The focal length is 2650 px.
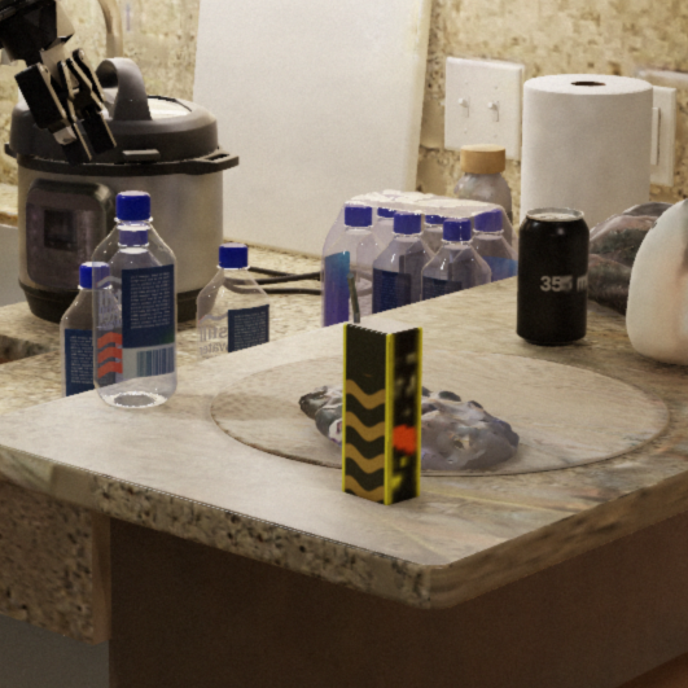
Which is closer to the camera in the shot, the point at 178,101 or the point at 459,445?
the point at 459,445

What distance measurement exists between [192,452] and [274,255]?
4.232 ft

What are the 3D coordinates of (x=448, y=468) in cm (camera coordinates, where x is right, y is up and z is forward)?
(8.2, -9.7, 207.2)

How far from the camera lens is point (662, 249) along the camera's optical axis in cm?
238.6

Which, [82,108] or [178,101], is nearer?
[82,108]

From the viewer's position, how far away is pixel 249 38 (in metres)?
3.42

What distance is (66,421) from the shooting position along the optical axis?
221.3 centimetres

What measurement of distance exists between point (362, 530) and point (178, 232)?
1.09 metres

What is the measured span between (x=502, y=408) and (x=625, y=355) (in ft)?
0.77

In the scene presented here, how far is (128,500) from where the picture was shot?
2.05m

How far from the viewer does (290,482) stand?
2.05m

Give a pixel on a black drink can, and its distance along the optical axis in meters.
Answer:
(550, 241), 2.438 meters

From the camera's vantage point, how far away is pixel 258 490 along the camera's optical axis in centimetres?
203.3

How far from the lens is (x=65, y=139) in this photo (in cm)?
255.5

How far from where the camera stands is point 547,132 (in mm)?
2930

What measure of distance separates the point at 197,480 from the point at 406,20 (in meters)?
1.31

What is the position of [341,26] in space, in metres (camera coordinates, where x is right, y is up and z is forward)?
(-0.003, 0.398, 3.323)

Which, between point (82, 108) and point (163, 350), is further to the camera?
point (82, 108)
